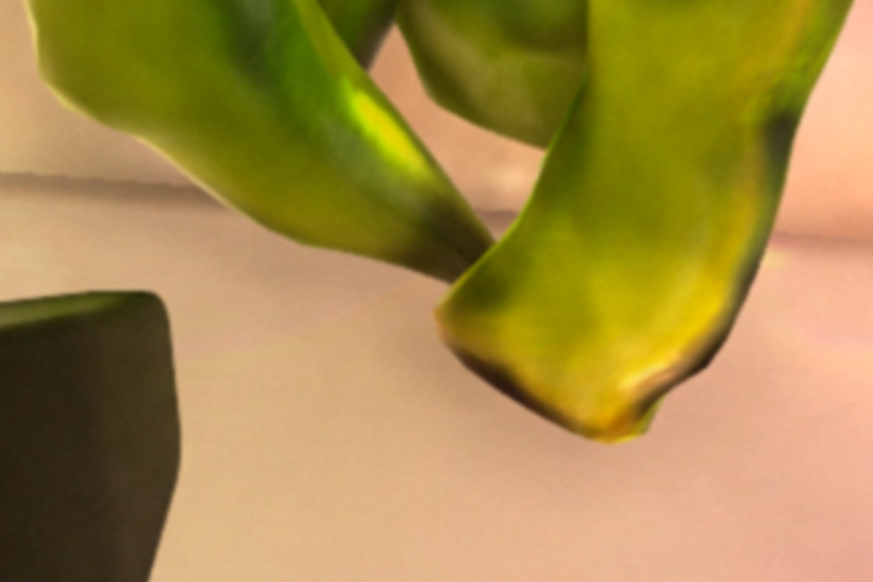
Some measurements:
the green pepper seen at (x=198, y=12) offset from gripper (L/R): left by 0.048 m
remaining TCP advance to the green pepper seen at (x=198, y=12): 0.101 m
